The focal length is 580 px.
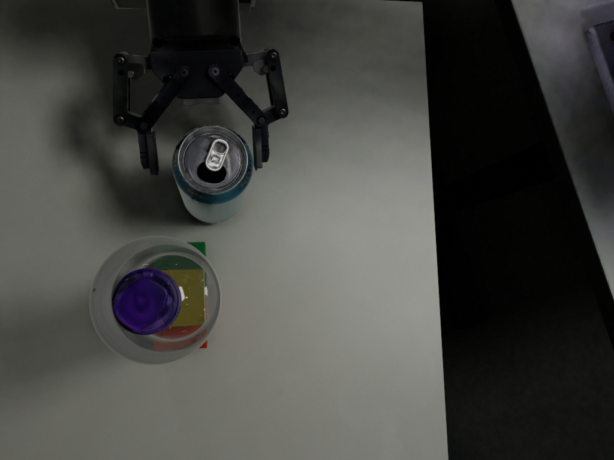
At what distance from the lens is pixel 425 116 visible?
663mm

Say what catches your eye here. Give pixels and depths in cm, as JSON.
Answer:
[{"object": "blue can", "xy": [208, 154], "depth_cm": 45.4}]

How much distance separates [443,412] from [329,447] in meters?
0.129

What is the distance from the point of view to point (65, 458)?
1.872ft

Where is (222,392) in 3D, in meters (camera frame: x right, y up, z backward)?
(-0.086, -0.167, -0.599)

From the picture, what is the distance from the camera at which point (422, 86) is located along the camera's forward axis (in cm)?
66.6

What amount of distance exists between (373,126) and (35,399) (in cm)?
44.8

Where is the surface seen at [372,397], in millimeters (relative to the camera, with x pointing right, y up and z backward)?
(70, -178, -623)

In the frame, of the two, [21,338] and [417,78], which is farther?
[417,78]

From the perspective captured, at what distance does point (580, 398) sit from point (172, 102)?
1281 millimetres

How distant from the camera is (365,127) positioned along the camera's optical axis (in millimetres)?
651

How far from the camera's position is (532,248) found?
1460 millimetres

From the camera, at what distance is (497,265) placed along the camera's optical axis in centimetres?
144.2

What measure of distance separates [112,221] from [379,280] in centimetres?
28.8

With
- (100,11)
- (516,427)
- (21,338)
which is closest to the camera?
(21,338)

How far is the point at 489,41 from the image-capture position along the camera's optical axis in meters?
1.498

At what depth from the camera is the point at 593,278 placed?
687 millimetres

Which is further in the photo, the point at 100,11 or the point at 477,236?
the point at 477,236
